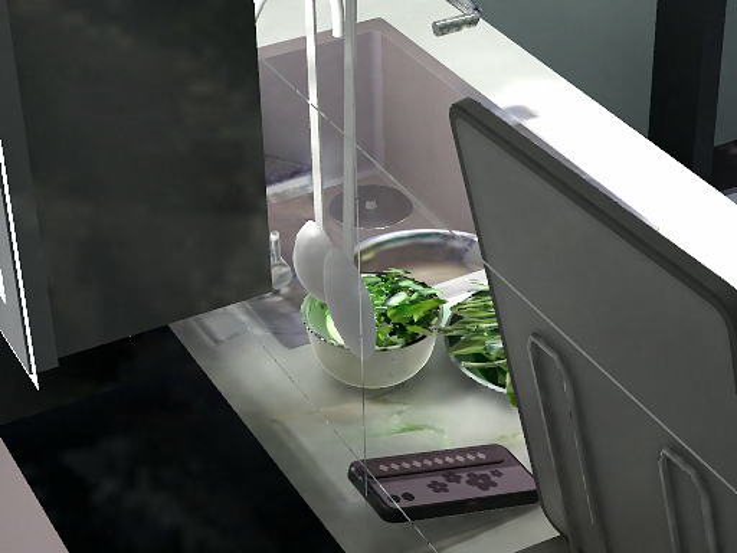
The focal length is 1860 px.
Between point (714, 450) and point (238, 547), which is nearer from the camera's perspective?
point (714, 450)

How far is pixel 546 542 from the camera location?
147.6cm

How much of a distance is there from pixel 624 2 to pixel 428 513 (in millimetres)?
2023

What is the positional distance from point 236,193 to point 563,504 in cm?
37.1

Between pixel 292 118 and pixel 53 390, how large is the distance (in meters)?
0.857

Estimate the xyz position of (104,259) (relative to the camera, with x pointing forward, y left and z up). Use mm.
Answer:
(1498, 213, 13)

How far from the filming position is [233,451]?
2.928 metres

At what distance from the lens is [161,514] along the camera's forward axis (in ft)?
9.203

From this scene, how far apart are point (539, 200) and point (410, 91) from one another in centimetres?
116.4

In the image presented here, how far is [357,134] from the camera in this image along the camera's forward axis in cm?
243.6

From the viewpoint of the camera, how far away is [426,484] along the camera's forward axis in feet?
5.094

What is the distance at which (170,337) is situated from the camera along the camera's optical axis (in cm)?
307.7

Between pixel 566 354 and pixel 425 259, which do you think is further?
pixel 425 259

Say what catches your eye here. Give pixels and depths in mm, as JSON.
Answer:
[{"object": "purple phone", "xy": [487, 465], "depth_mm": 1600}]

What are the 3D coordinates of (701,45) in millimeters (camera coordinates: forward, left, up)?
(3329, -598, 414)

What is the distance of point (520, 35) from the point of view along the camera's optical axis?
130.00 inches

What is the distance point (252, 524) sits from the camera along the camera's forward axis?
9.123 ft

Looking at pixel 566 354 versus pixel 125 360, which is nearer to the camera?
pixel 566 354
